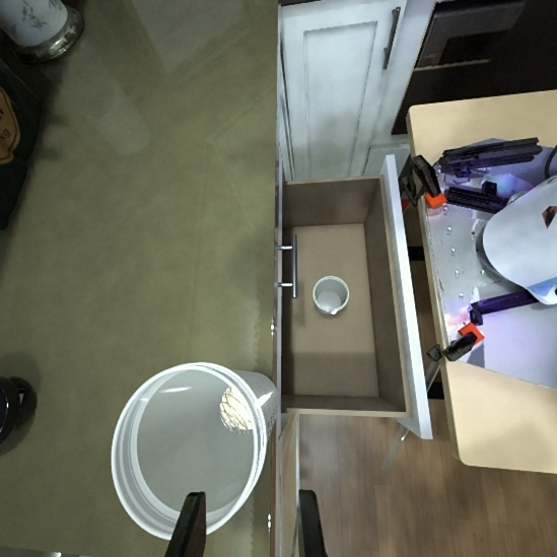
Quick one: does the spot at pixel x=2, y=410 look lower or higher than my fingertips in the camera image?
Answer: Higher.
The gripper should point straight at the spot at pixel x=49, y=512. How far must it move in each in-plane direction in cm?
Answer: Left by 26.3 cm, then down by 21.6 cm.
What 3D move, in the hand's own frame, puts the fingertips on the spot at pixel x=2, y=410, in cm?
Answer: Left by 34.4 cm, then down by 10.9 cm, then forward by 24.5 cm.
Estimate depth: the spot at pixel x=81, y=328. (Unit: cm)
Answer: 39.9 cm.
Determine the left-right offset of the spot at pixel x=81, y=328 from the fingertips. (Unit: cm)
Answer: Left by 27.0 cm.
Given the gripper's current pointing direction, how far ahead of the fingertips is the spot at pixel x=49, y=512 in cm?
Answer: 20.9 cm.
